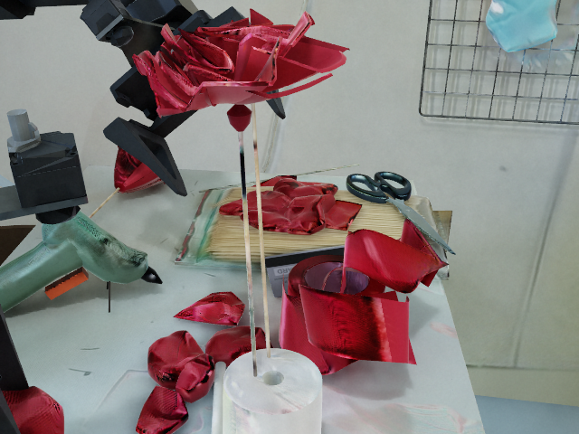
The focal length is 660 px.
The depth of the green hot glue gun at <109, 251> is 515 mm.
Between the point at <274, 26> and the red ribbon roll at <354, 308>, the distance is 176 mm.
In this image, the depth of the black handled scissors at <370, 196> is roughly 686 mm.
